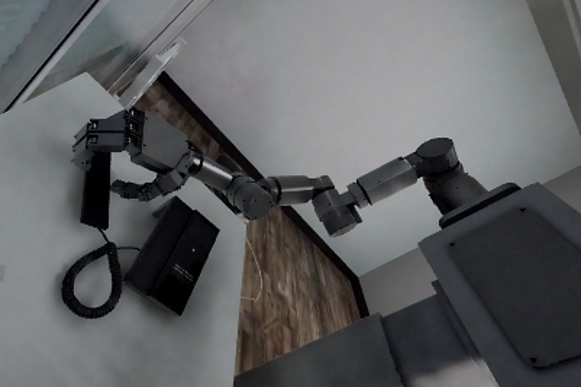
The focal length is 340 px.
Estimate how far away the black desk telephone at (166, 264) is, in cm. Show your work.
Real span ~ 19.4 cm
Edge pixels: (150, 301), (192, 208)
Span in pixels = sqrt((192 - 150)**2 + (301 - 208)**2) = 102 px
Distance from the camera = focal length * real span / span in pixels = 340 * 19.4 / 102 = 64.7 cm
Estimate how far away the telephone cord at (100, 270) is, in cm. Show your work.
Real span ~ 12.4 cm
Edge pixels: (77, 315), (115, 243)
Span in pixels = sqrt((115 - 77)**2 + (315 - 243)**2) = 81 px
Distance from the camera = focal length * real span / span in pixels = 340 * 12.4 / 81 = 52.0 cm
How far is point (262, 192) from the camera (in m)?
0.699
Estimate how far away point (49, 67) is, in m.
0.576
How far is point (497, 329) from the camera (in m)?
0.478
